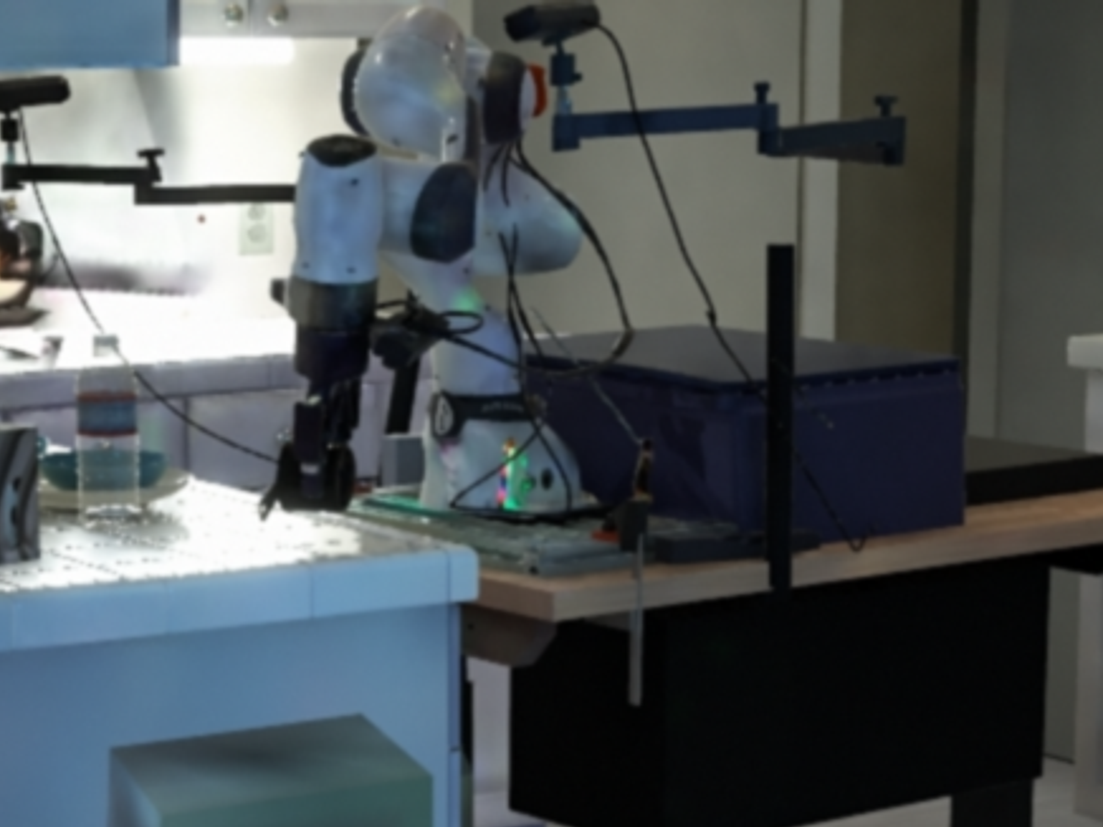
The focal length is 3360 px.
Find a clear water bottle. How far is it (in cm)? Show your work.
Pixel: (115, 426)
Endpoints: (110, 347), (110, 528)
Size in pixels = 528 − 347 = 181 px
Actual size ≈ 18.5 cm
Depth = focal length × actual size ÷ size in pixels = 3360 × 18.5 ÷ 181 = 343.4 cm
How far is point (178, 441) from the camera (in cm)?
513.2
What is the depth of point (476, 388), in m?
4.013
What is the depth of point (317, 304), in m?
3.294
